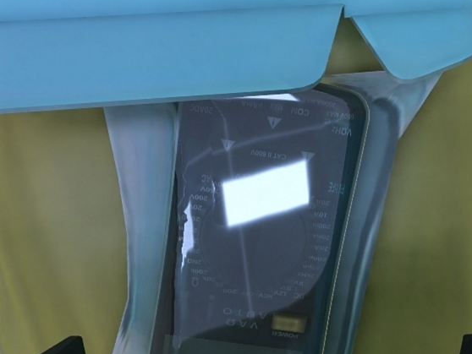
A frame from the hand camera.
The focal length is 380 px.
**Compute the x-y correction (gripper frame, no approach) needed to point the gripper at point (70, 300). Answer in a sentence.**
To center point (70, 300) on the tool axis, the gripper moves 0.103 m to the left and 0.051 m down.

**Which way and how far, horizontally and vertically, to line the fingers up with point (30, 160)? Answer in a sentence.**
Shift it 0.114 m to the left and 0.022 m up.

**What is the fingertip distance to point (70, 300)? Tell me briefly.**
0.142 m.

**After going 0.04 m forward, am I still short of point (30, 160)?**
Yes

